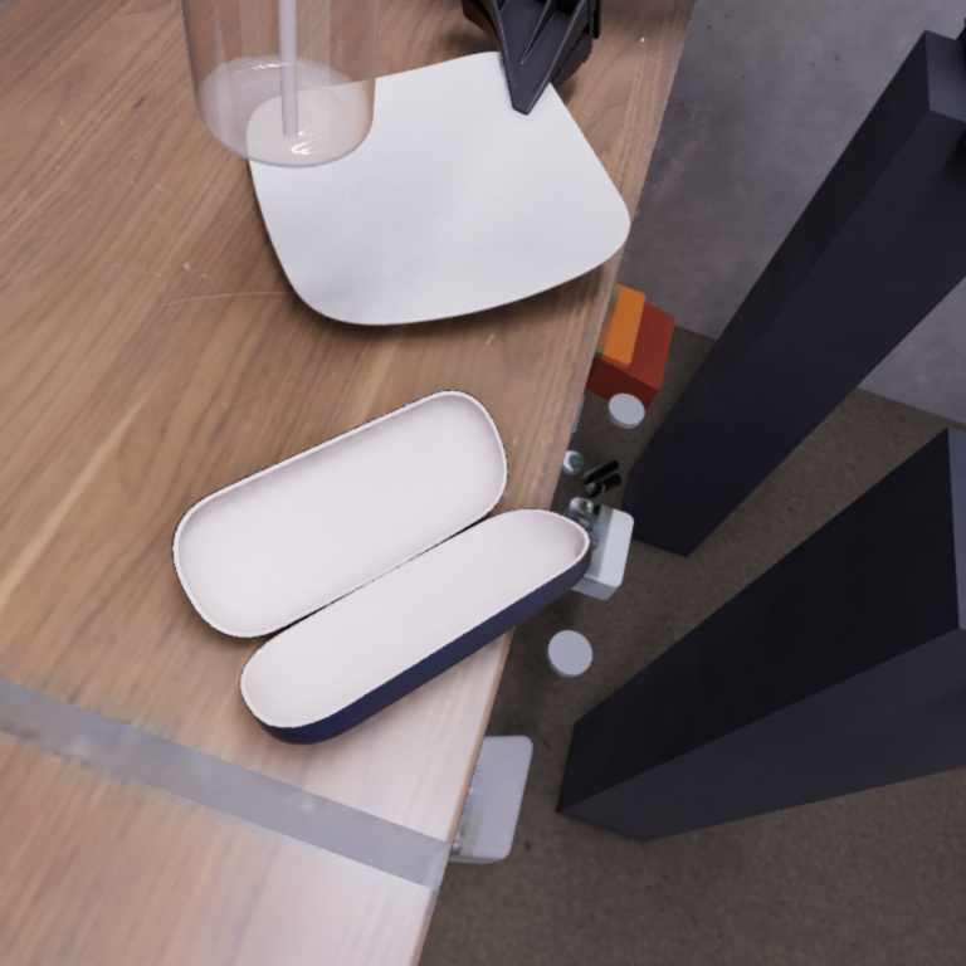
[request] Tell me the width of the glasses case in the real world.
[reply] 6 in
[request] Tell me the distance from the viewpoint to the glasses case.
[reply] 15 in
